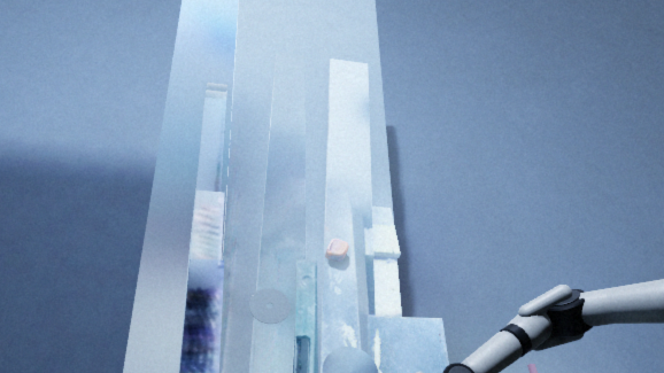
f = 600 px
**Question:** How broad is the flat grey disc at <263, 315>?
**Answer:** 3.7 inches

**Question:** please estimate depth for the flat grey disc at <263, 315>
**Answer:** 54.5 inches

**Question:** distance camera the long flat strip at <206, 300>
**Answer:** 35.9 inches

